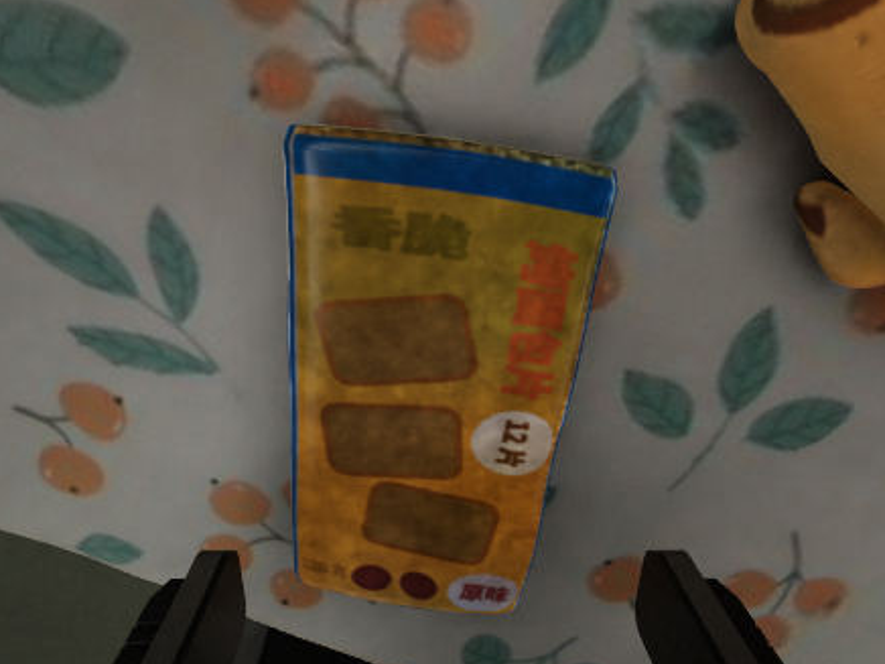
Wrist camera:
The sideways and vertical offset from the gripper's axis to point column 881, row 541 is 7 inches to the right and 2 inches down.
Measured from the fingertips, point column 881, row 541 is 8 inches away.
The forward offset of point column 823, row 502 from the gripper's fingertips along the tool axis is 3 inches.
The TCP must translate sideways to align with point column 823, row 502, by 6 inches to the right.
